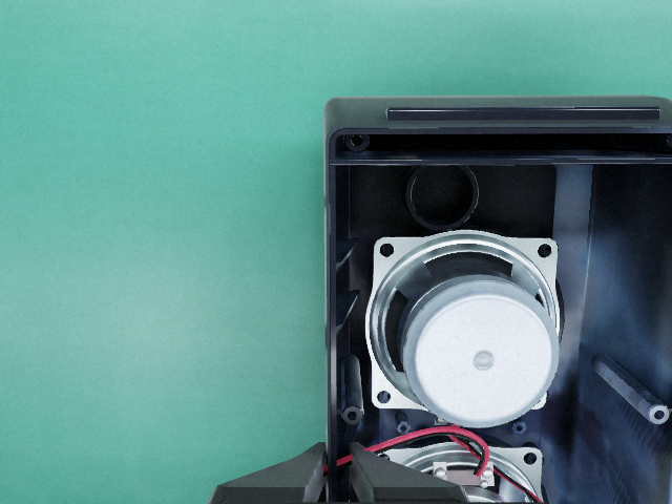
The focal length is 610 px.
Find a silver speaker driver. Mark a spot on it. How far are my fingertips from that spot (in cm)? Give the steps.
Where the fingertips would meet: at (337, 461), depth ≈ 19.8 cm
Silver speaker driver: at (484, 344), depth ≈ 17.9 cm
Ahead = object depth − fingertip depth = 17.9 − 19.8 = -1.9 cm
Right of the fingertips ≈ 4.3 cm
Down from the fingertips ≈ -4.1 cm
Total distance = √(ahead² + right² + down²) = √((-1.9)² + 4.3² + (-4.1)²) = 6.2 cm
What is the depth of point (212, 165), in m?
0.224
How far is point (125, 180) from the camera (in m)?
0.226
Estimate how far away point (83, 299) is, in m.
0.236
